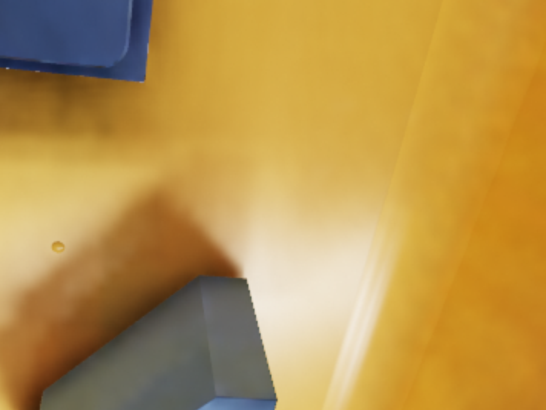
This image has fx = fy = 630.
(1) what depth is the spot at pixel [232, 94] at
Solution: 0.103 metres
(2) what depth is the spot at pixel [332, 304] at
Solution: 0.128 metres
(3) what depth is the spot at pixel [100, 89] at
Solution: 0.098 metres
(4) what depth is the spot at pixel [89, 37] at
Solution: 0.072 metres
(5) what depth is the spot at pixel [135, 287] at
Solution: 0.117 metres
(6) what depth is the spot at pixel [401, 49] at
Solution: 0.106 metres
